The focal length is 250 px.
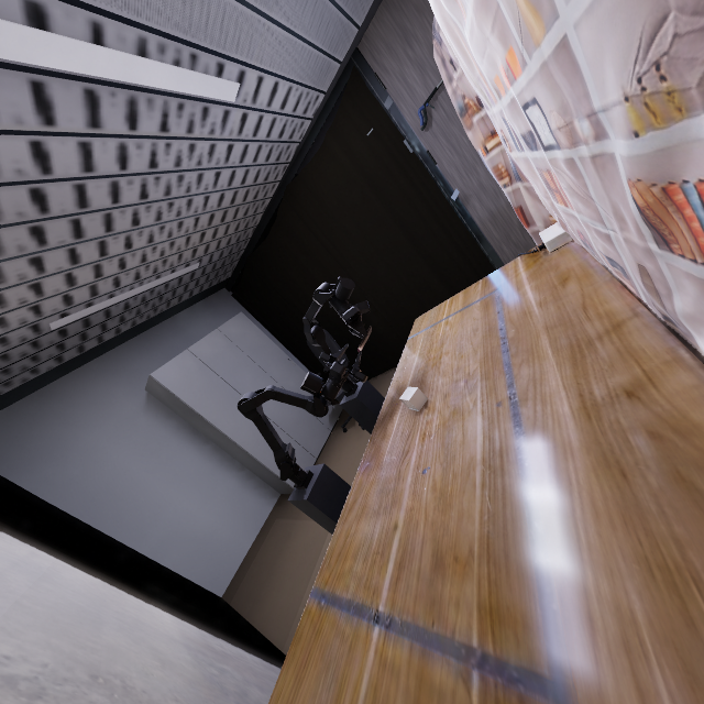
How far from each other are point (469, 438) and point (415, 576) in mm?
287

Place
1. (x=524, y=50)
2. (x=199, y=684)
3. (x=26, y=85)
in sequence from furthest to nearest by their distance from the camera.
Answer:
(x=26, y=85) → (x=199, y=684) → (x=524, y=50)

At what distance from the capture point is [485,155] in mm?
1127

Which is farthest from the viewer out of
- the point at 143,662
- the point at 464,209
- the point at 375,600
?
the point at 464,209

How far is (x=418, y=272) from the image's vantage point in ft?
8.199

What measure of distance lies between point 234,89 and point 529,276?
1740 mm

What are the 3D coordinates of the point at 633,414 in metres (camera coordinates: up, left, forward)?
(-0.097, -0.438, 0.388)

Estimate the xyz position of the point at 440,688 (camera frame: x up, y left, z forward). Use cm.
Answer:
(-43.2, -11.4, 32.0)

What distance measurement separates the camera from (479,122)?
3.417 feet

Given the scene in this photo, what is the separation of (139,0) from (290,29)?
806 mm

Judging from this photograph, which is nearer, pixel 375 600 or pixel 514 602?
pixel 514 602

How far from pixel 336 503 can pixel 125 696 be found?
0.613 meters

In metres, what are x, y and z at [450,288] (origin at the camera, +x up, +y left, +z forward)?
(0.626, -0.975, 2.465)

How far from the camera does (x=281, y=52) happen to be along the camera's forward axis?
1.359 metres

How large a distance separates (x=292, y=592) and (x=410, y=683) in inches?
77.91

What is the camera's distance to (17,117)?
0.818 m

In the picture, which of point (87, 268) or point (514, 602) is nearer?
point (514, 602)

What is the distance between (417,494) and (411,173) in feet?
7.715

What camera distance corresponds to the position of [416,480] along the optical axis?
59.3 cm

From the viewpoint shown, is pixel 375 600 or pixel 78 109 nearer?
pixel 375 600

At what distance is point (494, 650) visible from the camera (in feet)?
1.020

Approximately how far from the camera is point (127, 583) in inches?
40.89

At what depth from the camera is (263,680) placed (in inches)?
33.56
